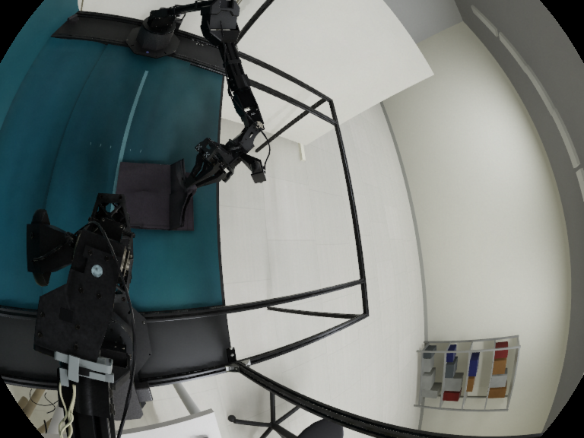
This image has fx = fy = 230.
Can you estimate how far point (x=163, y=272) is from point (x=192, y=293)?
a: 4 inches
b: 2 inches
c: 8 inches
d: 16 inches

a

How far does the camera sit from point (x=338, y=131)?
a: 28 inches
b: 45 inches

b

Quick one: depth of point (x=176, y=341)?
a: 18 inches
b: 63 inches
c: 34 inches

a

Depth comparison between point (x=147, y=389) and point (x=192, y=293): which is farther?
a: point (x=192, y=293)
b: point (x=147, y=389)

a

does the camera sit more than 9 inches from point (x=83, y=173)
a: Yes
b: No

a

